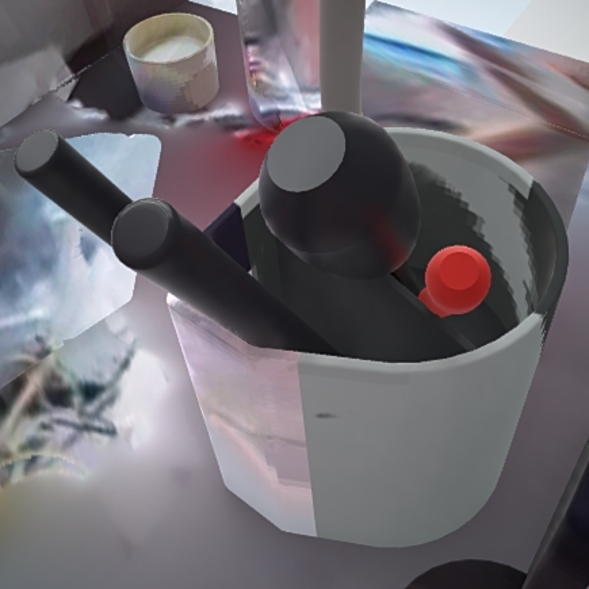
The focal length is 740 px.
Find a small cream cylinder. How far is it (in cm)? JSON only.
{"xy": [173, 44], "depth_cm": 47.5}
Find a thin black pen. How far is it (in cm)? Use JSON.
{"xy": [50, 150], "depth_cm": 15.2}
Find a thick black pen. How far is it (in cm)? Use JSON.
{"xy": [169, 256], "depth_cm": 13.2}
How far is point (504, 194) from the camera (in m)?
0.243
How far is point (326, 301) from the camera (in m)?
0.253
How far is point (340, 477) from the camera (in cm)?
24.2
